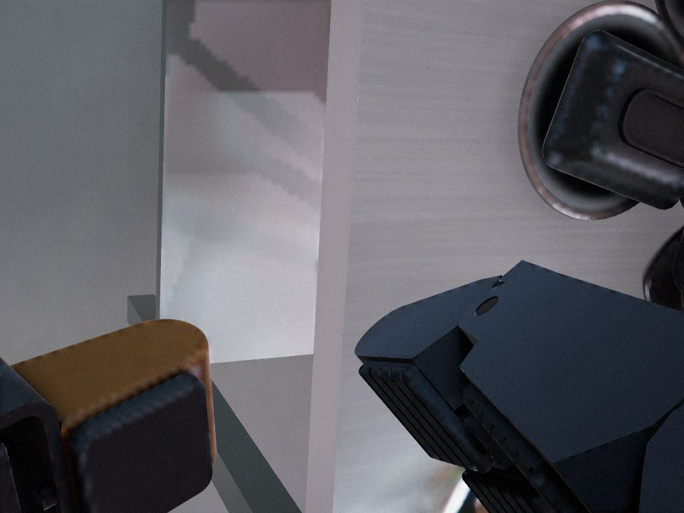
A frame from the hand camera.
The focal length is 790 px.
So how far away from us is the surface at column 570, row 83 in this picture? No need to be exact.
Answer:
The depth is 38 cm.
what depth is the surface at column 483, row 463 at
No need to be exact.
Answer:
12 cm.
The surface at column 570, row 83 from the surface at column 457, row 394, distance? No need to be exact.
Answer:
Somewhere around 29 cm.
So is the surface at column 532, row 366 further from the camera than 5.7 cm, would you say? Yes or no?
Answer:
yes
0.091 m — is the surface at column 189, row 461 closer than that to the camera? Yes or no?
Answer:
no
